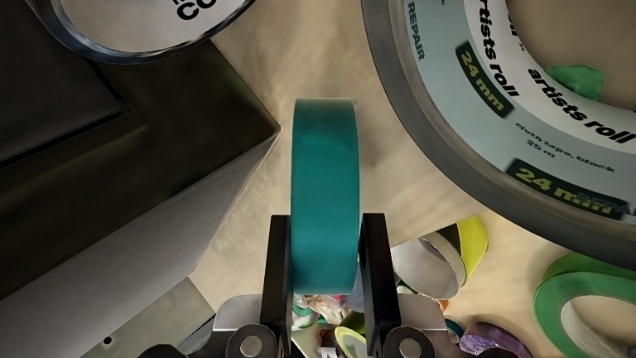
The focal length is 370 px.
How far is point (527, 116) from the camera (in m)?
0.084
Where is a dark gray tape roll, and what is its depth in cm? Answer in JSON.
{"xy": [478, 137], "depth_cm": 7.6}
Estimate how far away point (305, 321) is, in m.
0.630
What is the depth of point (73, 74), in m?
0.166
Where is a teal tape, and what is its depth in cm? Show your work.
Position in the image: (334, 264)
Edges: (325, 97), (325, 294)
Apparent span = 294 − 97 = 197 px
Real span ≈ 6.4 cm
Distance from the camera = focal length × real span / apparent span = 370 × 6.4 / 197 = 12.0 cm
